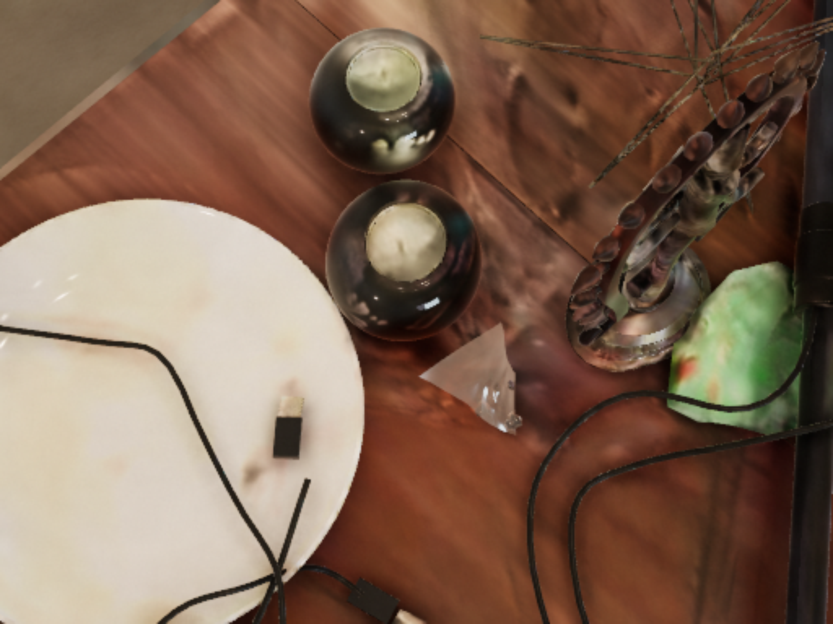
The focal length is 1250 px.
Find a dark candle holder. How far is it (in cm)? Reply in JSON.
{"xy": [414, 257], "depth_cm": 60.3}
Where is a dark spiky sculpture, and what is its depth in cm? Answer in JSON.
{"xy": [651, 306], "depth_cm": 62.1}
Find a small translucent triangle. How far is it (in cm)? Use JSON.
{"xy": [464, 371], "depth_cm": 59.2}
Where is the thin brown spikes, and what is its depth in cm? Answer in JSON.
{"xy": [703, 78], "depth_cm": 58.4}
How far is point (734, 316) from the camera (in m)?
0.647
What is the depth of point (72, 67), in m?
1.543
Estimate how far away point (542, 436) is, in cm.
63.2
